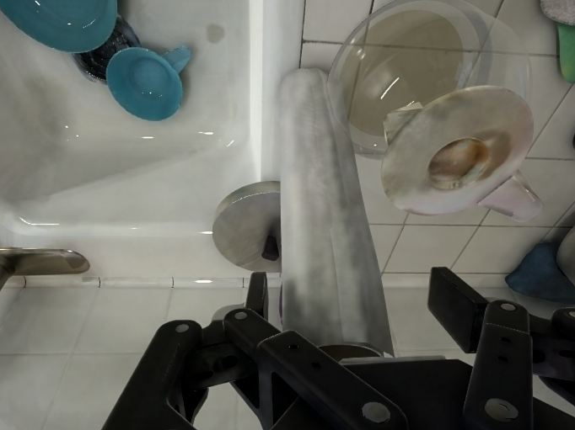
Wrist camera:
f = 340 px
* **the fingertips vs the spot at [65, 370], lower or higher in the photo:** higher
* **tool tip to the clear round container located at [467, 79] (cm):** 15.3
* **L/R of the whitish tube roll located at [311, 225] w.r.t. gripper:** left
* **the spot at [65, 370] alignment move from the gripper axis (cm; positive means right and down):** (-31.2, 23.1)
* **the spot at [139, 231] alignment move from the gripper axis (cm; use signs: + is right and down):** (-22.5, 6.7)
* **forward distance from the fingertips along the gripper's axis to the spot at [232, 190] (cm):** 36.1
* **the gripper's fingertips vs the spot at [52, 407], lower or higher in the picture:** higher
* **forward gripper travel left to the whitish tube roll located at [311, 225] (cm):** 1.4
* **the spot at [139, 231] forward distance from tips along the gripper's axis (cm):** 30.2
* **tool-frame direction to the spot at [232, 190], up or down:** down
